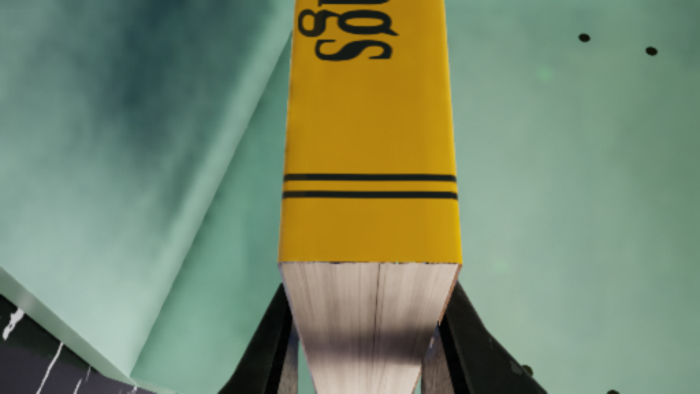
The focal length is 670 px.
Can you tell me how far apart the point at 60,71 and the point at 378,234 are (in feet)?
0.334

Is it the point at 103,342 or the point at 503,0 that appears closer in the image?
the point at 103,342

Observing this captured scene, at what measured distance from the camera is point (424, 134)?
8.9 centimetres

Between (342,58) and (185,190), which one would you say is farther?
(185,190)

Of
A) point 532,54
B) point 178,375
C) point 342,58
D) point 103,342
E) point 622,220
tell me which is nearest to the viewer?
point 342,58

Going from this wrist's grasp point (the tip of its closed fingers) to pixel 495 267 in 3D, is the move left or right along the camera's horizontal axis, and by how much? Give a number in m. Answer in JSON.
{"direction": "right", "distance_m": 0.051}

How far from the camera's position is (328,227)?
3.28 inches

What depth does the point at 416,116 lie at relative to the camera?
9.1 cm

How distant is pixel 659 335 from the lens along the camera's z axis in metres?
0.229

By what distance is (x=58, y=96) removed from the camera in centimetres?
15.2

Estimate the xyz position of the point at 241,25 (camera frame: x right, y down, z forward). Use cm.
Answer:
(-4.0, -6.3, 24.5)

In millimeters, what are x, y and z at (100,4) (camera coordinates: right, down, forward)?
(-59, -46, 159)

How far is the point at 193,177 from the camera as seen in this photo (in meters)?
0.237

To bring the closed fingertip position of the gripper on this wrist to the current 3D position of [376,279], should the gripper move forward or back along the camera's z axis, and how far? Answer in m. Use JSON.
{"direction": "back", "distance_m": 0.045}

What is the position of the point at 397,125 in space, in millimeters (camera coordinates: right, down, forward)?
(6, -10, 90)

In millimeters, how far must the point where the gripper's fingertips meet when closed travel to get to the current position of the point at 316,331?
25

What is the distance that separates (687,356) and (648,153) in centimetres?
8.2

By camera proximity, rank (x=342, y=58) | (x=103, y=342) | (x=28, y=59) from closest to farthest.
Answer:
(x=342, y=58) → (x=28, y=59) → (x=103, y=342)

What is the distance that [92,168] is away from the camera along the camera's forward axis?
0.567 ft

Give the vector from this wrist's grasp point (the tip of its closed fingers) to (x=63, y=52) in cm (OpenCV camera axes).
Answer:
(-6.7, -5.5, 1.7)

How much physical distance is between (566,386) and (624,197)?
0.259ft

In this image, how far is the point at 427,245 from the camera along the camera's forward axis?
82 mm

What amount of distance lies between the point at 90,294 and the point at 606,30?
0.790ft

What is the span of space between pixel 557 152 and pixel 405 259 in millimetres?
202

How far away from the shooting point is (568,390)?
0.220 meters

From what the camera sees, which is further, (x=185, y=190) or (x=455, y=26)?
(x=455, y=26)

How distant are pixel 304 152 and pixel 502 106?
206mm
